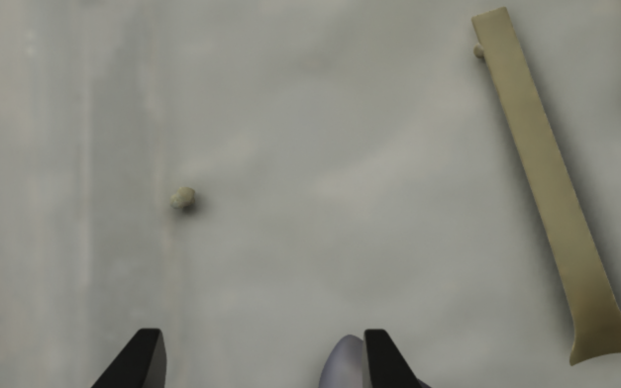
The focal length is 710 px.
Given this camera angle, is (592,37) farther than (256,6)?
No

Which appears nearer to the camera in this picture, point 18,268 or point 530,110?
point 530,110

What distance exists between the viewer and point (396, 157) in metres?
0.212

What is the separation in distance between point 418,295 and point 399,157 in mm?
41

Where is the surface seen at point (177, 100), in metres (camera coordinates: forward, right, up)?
(0.226, -0.042, 0.030)

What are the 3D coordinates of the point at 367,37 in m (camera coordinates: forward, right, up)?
(0.213, 0.017, 0.046)

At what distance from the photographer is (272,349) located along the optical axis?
0.220 meters

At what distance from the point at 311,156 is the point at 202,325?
0.211 feet

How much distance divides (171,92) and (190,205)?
3.6cm

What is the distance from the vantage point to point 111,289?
220 mm

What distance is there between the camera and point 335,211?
216 millimetres

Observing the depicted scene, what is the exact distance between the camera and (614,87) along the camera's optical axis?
0.199 meters

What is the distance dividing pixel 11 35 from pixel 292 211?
0.104m

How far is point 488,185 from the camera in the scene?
0.205m

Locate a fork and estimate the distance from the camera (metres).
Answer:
(595,320), 0.192 metres

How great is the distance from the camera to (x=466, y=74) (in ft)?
0.680

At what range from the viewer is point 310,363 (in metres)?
0.217
